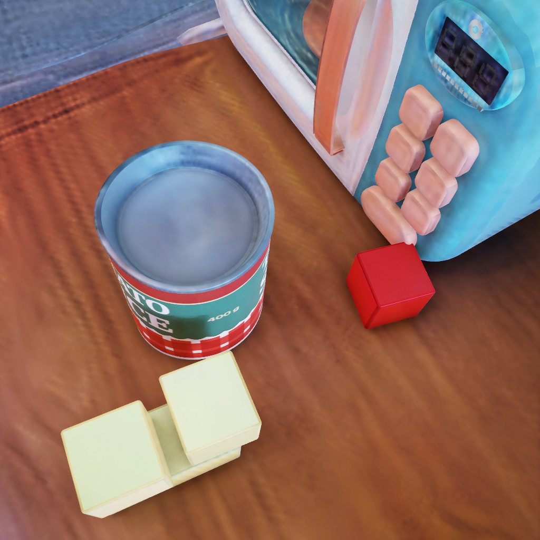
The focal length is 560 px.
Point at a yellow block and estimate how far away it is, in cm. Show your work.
Pixel: (111, 474)
Edge pixels: (72, 478), (159, 443)
Apparent size = √((159 − 72)² + (478 − 443)²) = 94 px
True size ≈ 3.1 cm
Depth = focal length × true size / apparent size = 560 × 3.1 / 94 = 18.5 cm
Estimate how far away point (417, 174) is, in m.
0.237
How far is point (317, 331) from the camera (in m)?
0.279
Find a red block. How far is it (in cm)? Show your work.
Pixel: (397, 273)
Edge pixels: (352, 297), (425, 269)
Apparent size = √((425 − 352)² + (297 − 269)²) = 78 px
True size ≈ 3.9 cm
Depth = focal length × true size / apparent size = 560 × 3.9 / 78 = 28.0 cm
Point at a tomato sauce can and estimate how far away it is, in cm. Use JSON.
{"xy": [154, 223], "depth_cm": 21.9}
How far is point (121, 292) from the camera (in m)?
0.282
